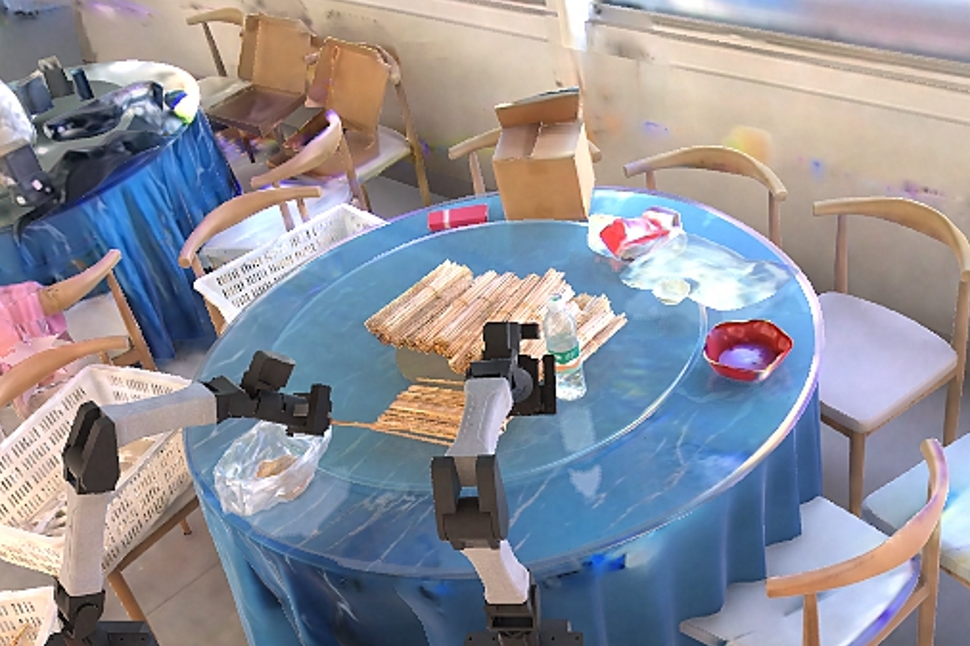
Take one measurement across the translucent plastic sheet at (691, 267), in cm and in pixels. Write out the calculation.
Physical size ≈ 33.0 cm
Opposite edges: (641, 255), (778, 290)
Size in pixels = √((778 - 641)² + (290 - 255)²) = 141 px
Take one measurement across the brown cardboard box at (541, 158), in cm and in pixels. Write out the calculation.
Physical size ≈ 25.0 cm
Opposite edges: (493, 167), (588, 151)
Size in pixels = √((588 - 493)² + (167 - 151)²) = 96 px
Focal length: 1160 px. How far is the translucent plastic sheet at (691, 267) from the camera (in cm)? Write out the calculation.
Depth = focal length × physical size / size in pixels = 1160 × 33.0 / 141 = 271.5 cm
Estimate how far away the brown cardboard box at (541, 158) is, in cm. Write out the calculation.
Depth = focal length × physical size / size in pixels = 1160 × 25.0 / 96 = 302.1 cm
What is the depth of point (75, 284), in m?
3.25
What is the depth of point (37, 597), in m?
2.40
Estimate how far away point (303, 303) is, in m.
2.84
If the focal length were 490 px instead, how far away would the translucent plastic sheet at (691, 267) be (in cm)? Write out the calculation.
Depth = focal length × physical size / size in pixels = 490 × 33.0 / 141 = 114.7 cm
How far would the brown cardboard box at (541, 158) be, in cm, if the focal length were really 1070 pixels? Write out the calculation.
Depth = focal length × physical size / size in pixels = 1070 × 25.0 / 96 = 278.6 cm
